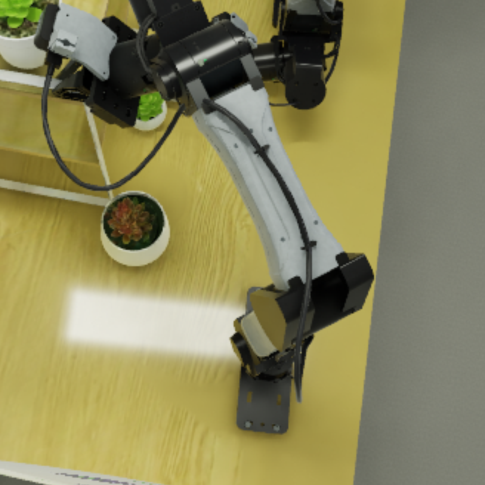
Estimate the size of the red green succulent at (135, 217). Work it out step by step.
Real size ~ 10.6 cm
Edge pixels: (135, 191), (135, 265)
Size in pixels = 265 - 191 = 74 px
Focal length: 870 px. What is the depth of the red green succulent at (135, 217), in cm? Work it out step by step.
Depth = focal length * real size / size in pixels = 870 * 10.6 / 74 = 124.6 cm
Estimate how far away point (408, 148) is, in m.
2.10
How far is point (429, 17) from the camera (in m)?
2.20
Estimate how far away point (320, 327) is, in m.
0.84
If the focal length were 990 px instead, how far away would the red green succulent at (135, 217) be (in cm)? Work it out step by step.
Depth = focal length * real size / size in pixels = 990 * 10.6 / 74 = 141.8 cm
